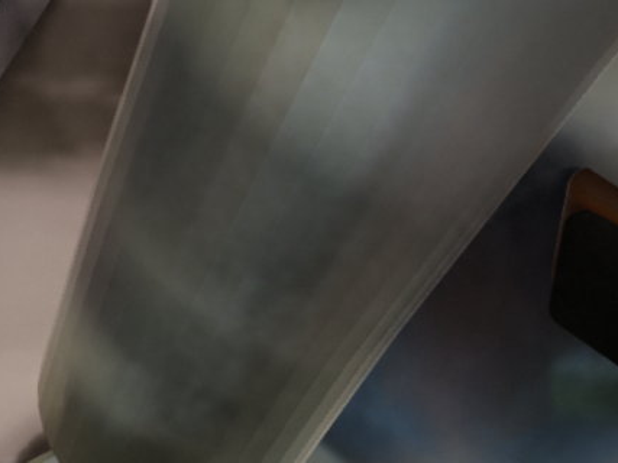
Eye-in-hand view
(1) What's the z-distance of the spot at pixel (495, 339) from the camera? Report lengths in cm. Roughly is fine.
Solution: The camera is 15 centimeters from the spot at pixel (495, 339).
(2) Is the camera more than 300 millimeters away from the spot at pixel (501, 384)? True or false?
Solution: false
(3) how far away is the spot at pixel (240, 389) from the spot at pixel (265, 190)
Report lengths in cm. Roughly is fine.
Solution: My estimate is 4 centimeters.
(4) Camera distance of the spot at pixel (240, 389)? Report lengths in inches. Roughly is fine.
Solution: Maybe 5 inches.
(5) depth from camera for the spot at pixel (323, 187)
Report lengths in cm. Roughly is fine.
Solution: Depth: 9 centimeters.
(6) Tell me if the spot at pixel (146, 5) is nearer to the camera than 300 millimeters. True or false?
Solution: true
